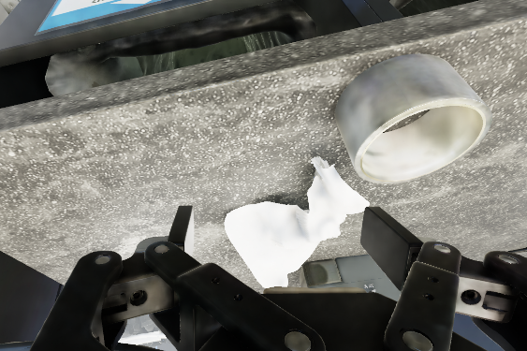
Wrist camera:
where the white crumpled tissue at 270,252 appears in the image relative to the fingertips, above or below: below
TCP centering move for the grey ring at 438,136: 0.14 m to the right / 0.03 m up
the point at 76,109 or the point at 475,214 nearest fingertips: the point at 76,109
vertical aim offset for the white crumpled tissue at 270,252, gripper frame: 0.12 m down
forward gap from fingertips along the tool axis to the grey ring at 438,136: 0.08 m
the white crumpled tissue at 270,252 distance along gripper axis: 0.15 m
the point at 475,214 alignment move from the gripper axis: 0.31 m to the right / 0.11 m down
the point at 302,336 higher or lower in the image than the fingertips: lower
